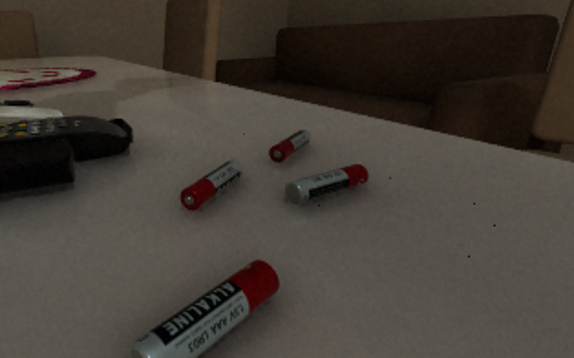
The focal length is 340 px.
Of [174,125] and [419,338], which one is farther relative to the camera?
[174,125]

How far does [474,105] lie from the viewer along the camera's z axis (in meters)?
1.629

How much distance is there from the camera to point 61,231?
0.372ft

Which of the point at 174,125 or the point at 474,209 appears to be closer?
the point at 474,209

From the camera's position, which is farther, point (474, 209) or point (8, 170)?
point (474, 209)

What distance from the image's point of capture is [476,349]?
0.103 metres

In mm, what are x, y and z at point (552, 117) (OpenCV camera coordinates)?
(713, -204, 1327)

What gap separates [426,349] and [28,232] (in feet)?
0.425

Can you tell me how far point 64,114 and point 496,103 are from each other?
5.688 feet

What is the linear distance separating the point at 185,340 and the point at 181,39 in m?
1.350

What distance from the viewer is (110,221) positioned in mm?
125

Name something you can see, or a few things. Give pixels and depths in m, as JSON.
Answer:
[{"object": "large black remote", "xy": [116, 141], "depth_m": 0.180}]

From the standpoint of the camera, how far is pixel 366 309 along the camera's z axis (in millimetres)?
108

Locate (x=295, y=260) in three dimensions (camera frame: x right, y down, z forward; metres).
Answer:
(-0.002, 0.026, 0.123)

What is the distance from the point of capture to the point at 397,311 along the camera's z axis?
0.110 metres

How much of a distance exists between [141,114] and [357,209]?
0.749 ft

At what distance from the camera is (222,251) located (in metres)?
0.120

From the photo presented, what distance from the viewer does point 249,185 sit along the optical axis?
173 mm
